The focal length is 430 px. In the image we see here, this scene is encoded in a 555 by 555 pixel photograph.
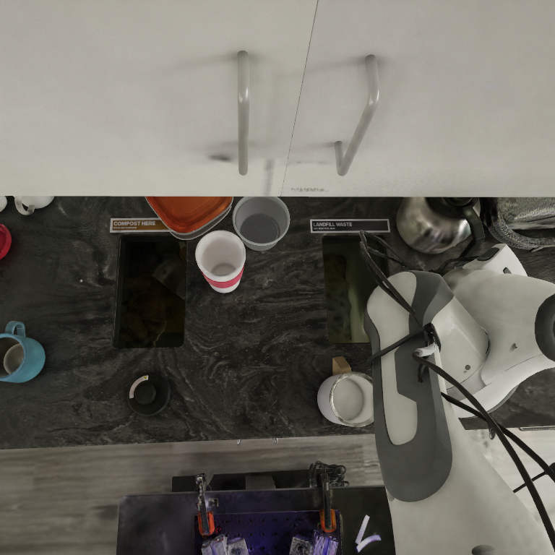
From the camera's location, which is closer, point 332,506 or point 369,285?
point 332,506

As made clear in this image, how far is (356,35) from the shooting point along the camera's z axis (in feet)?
0.864

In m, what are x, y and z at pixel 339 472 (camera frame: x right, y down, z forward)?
(0.224, 0.705, 1.548)

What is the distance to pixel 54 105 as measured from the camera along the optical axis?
31.5 cm

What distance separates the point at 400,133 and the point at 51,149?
30.0 cm

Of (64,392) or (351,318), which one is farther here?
(351,318)

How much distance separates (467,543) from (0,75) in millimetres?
429

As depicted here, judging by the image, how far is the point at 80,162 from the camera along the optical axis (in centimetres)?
38.9

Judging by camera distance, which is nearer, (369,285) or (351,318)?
(369,285)

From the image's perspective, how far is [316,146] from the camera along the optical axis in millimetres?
379

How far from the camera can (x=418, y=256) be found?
95.8 centimetres

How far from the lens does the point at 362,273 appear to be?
141.7 centimetres

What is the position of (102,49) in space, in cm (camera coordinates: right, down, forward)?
(-10.9, -14.2, 26.7)

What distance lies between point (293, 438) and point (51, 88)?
5.115 feet

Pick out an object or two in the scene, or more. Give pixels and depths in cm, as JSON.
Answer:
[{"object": "silver coffee carafe", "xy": [453, 224], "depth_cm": 84.4}, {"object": "black round lid", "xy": [153, 390], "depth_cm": 79.5}, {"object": "plastic food container", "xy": [199, 231], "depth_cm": 88.9}, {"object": "white cup", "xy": [220, 264], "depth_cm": 90.6}, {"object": "white canister", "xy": [353, 392], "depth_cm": 83.6}, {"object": "blue mug", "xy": [21, 353], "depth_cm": 82.7}]

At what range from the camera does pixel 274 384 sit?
85.9 cm

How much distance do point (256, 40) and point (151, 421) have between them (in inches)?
28.99

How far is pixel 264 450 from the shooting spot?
64.01 inches
